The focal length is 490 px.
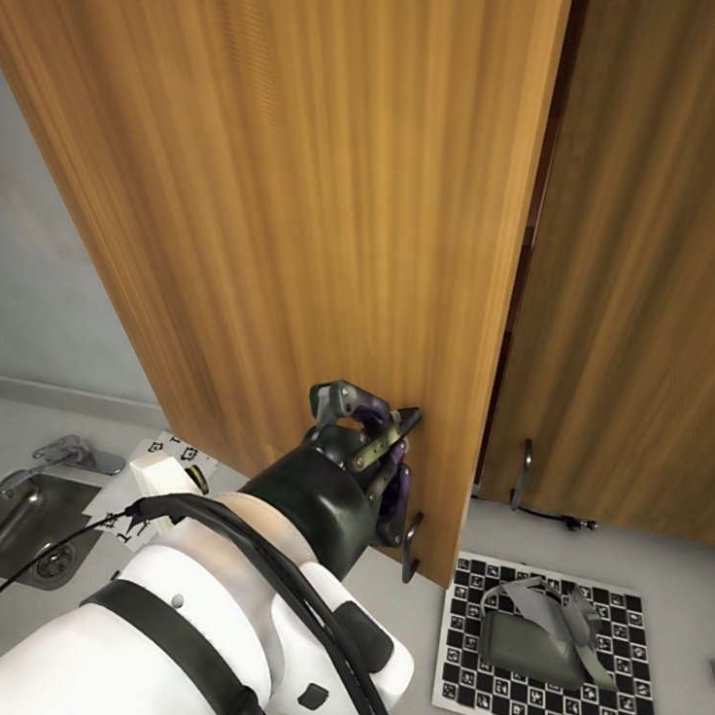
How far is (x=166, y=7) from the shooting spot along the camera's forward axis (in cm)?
29.2

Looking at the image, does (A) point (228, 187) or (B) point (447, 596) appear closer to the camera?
(A) point (228, 187)

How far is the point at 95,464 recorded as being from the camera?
131.3cm

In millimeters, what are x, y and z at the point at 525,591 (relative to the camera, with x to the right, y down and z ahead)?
(321, 448, 936)

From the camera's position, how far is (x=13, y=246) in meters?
1.077

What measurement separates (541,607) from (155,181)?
0.947 meters

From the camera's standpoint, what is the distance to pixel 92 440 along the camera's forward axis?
139.9cm

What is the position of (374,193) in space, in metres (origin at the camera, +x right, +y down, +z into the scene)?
(0.010, -0.098, 0.293)

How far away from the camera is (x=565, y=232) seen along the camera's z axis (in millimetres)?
386

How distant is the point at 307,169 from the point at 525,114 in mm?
138

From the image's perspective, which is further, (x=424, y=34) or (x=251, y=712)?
(x=424, y=34)

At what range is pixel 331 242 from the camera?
33.5 centimetres

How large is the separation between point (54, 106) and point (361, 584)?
100.0cm

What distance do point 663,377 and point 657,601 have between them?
81.7 centimetres

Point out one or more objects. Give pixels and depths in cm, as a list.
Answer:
- tap spout [8, 493]: 111.6 cm
- grey-green rounded box [511, 646]: 88.1 cm
- faucet [109, 466]: 131.1 cm

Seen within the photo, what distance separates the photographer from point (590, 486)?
580mm

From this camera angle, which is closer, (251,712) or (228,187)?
(251,712)

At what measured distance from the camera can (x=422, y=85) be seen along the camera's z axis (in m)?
0.241
